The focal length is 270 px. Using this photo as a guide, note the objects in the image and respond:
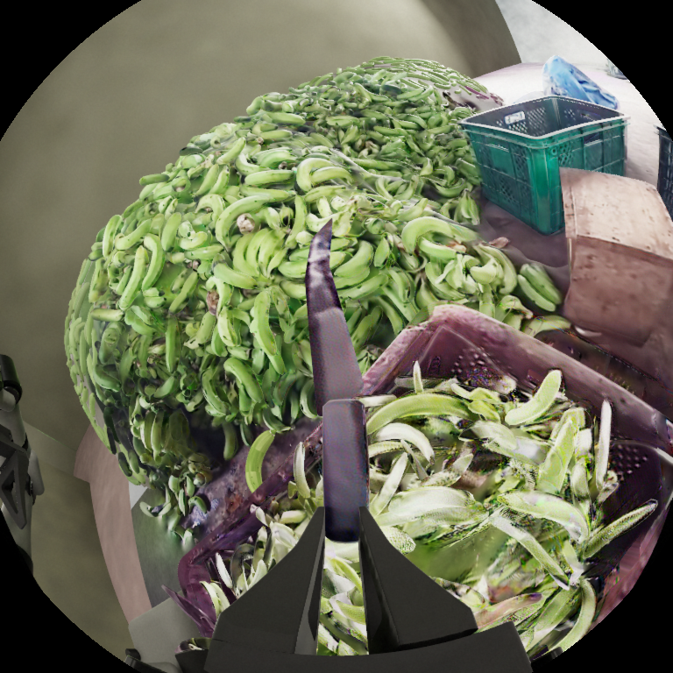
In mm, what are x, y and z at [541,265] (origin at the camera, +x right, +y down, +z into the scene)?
(485, -167, 491)

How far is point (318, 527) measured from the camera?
8.4cm

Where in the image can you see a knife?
(342, 520)

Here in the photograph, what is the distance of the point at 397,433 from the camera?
0.22 meters

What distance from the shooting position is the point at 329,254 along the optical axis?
163mm

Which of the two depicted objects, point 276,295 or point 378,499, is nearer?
point 378,499

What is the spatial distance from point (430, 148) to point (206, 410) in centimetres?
126.9

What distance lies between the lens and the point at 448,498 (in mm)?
140

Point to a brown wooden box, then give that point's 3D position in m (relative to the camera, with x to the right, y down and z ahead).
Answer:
(613, 243), at (0.418, -0.141, 0.230)

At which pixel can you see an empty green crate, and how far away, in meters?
[548, 128], 0.558 meters

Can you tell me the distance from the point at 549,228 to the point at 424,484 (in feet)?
2.47

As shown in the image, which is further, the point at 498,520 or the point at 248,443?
the point at 248,443

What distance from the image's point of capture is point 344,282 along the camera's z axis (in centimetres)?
54.4

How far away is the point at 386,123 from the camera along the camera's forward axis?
0.88 metres

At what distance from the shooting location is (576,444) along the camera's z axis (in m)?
0.14

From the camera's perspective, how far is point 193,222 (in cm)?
55.5

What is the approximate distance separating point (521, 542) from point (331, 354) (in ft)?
0.58

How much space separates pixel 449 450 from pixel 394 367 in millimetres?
102

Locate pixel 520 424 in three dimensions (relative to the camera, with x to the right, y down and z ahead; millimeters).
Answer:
(165, 79, 193)

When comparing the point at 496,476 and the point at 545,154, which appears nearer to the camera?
the point at 496,476
